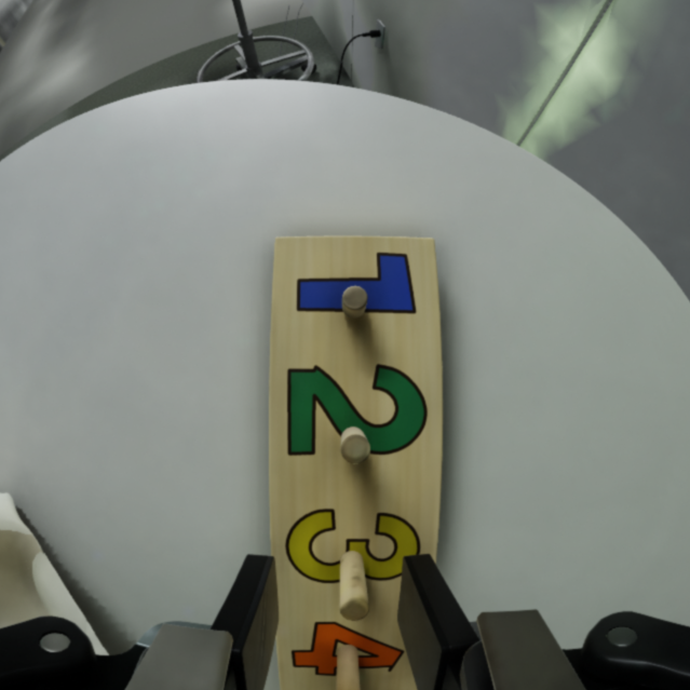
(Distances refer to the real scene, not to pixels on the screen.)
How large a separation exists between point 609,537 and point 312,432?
14.2 cm

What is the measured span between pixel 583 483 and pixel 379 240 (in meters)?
0.126

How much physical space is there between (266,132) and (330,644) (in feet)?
0.678

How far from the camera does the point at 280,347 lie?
10.9 cm

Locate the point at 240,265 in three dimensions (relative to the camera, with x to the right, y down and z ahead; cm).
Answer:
(-3.9, -3.0, 12.7)

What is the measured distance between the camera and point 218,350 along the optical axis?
12.3cm

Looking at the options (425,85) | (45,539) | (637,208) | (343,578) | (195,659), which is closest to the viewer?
(195,659)

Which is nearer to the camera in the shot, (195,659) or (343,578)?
(195,659)

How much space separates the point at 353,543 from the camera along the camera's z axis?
10.1cm

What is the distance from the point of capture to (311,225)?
0.130 metres

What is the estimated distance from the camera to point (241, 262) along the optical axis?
12.7 cm

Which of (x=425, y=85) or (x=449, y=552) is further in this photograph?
(x=425, y=85)

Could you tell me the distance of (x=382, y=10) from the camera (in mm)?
772

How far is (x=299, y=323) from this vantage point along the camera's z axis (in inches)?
4.35

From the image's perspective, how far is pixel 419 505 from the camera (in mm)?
103

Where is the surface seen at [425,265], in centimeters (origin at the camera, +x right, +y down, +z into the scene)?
(2.7, -2.6, 11.4)

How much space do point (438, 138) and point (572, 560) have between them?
7.62 inches

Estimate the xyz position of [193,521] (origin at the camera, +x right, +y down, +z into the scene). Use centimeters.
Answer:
(-5.6, 6.6, 11.4)

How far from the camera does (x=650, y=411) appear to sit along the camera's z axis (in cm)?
12.1

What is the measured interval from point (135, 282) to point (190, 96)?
0.104m

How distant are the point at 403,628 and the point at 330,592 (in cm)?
3.9

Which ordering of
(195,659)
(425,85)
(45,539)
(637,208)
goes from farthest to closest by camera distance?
1. (425,85)
2. (637,208)
3. (45,539)
4. (195,659)
